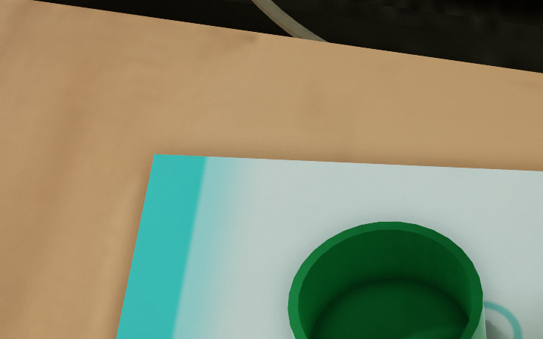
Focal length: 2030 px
The z-distance from the camera to the spot at pixel (172,302) is 0.338 m.
From the look of it, the white cable at (292,29) is 0.537 m from the camera.
The distance between the lens and the spot at pixel (446,188) is 0.345 m.
The depth of the spot at pixel (141,241) is 0.346 m.
Measured in 3D, the distance from the spot at pixel (444,331) to the white cable at (292,29) is 0.221 m.
